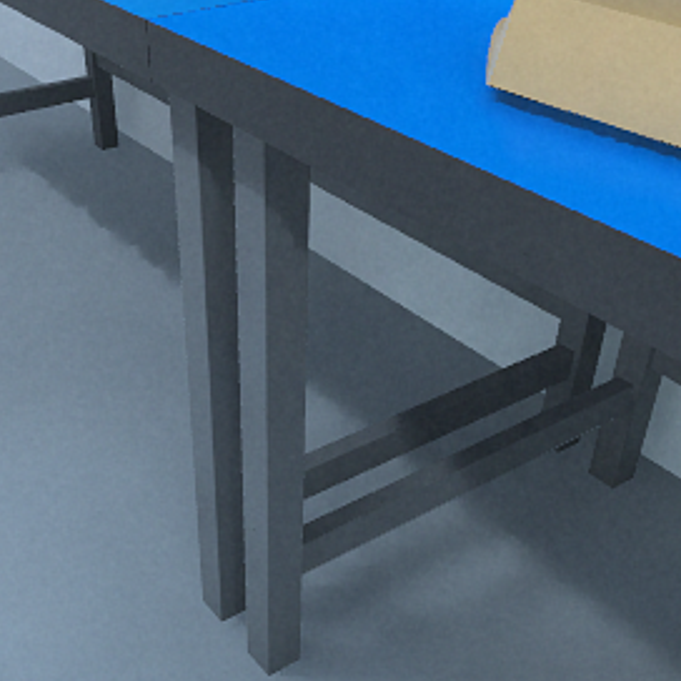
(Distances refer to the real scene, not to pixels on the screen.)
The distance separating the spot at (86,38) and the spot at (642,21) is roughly 21 in.
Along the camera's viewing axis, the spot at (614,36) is 24 in out.
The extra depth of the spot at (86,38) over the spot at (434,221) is 12 in.
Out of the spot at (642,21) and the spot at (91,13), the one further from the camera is the spot at (91,13).
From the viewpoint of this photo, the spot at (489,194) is 22 in away.
